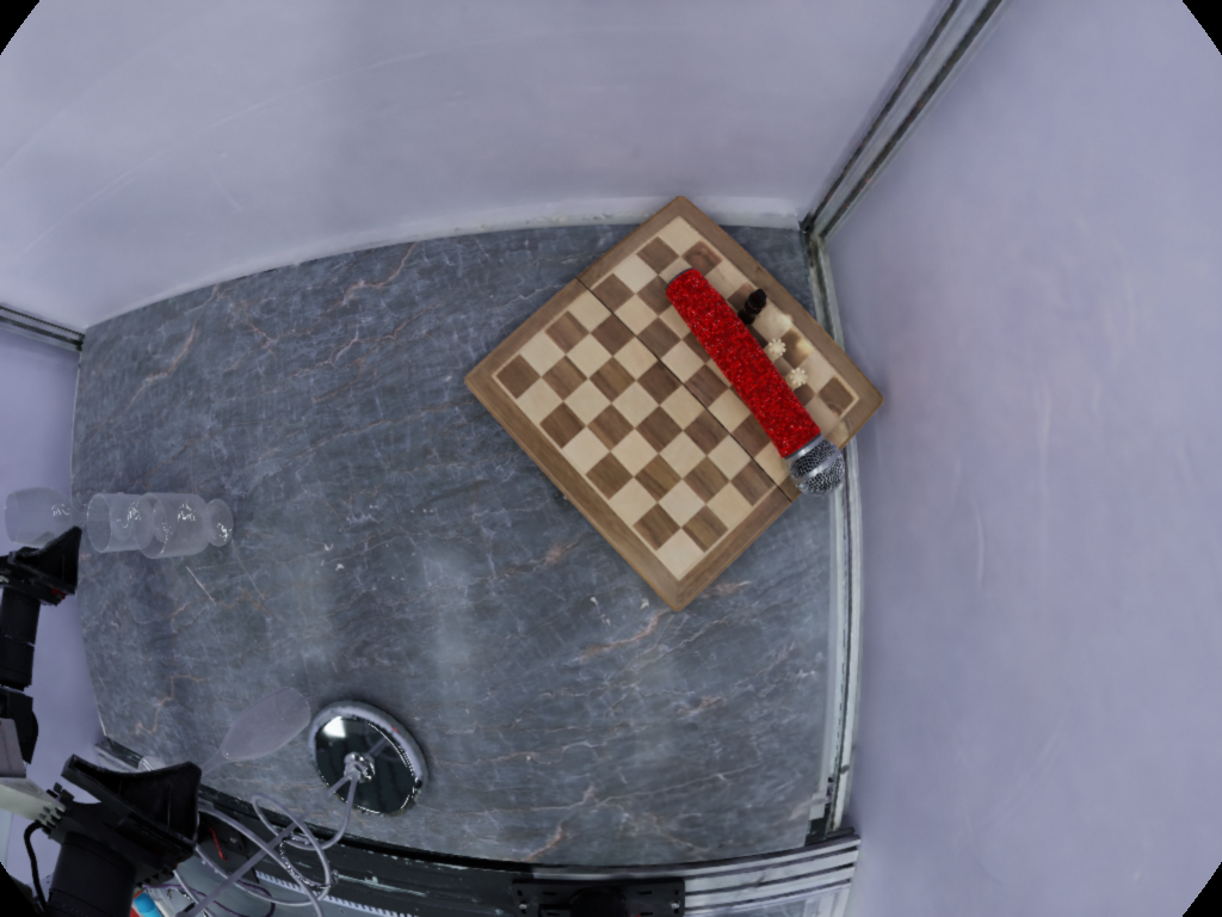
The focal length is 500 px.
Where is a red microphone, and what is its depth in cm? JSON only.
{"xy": [826, 465], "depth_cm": 38.9}
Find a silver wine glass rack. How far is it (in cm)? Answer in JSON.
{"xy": [339, 752], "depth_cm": 42.9}
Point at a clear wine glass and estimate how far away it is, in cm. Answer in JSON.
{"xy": [247, 739], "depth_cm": 32.3}
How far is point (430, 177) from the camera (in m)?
0.424
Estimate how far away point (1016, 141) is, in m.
0.202
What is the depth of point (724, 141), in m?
0.397
